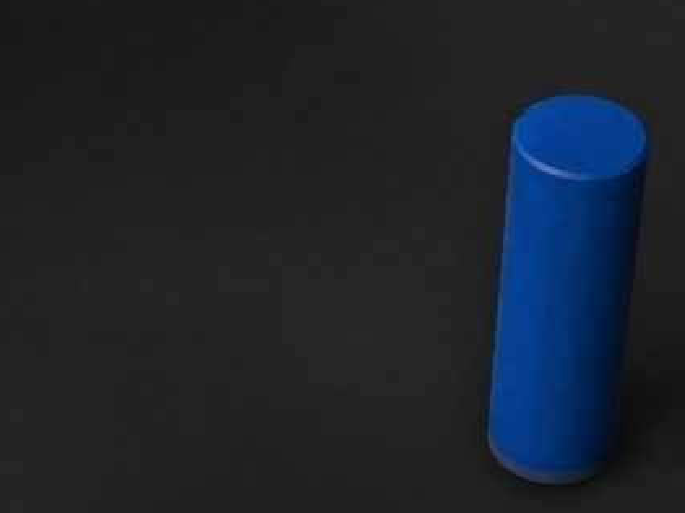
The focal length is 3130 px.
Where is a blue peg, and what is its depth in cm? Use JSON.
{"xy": [567, 439], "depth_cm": 38.4}
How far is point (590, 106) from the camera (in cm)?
37.1
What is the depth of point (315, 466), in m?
0.390
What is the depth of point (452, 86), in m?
0.455
